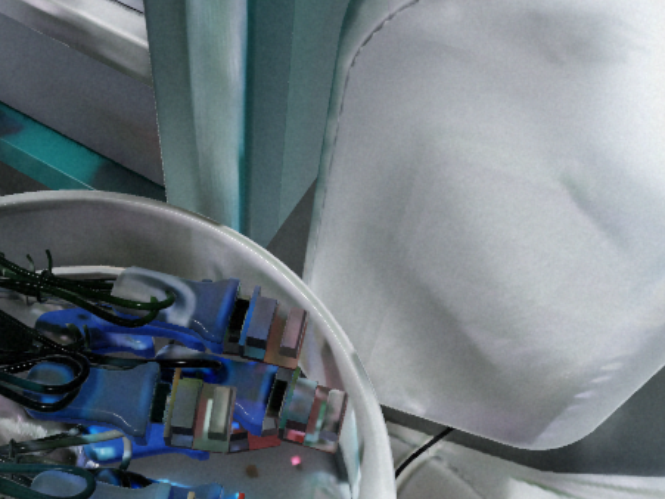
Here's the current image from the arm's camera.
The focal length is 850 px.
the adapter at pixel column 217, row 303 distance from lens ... 375 mm
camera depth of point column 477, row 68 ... 391 mm
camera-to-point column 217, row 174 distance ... 495 mm
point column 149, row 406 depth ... 346 mm
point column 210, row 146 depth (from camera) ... 473 mm
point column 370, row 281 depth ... 532 mm
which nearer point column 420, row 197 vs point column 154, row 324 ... point column 154, row 324
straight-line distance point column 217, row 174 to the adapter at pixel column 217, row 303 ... 139 mm
